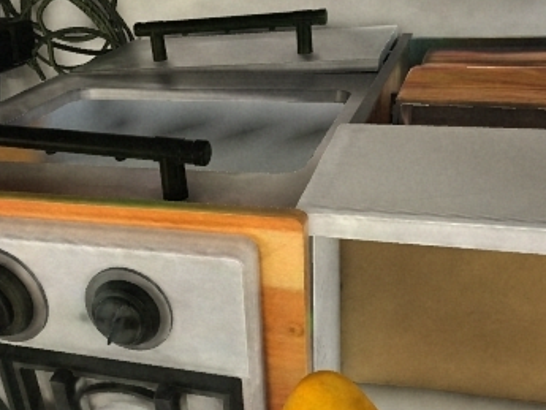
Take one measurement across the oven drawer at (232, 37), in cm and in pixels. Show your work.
Real size ≈ 6.1 cm
Edge pixels: (232, 16), (232, 74)
Size in the image = 74 − 16 = 58 px
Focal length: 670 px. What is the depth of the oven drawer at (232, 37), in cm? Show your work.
Distance from the camera = focal length × real size / size in the image = 670 × 6.1 / 58 = 70.5 cm
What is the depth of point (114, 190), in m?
0.413
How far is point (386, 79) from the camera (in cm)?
58.5
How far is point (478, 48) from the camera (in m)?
0.721
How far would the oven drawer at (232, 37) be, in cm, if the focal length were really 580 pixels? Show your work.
Distance from the camera = focal length × real size / size in the image = 580 × 6.1 / 58 = 61.0 cm
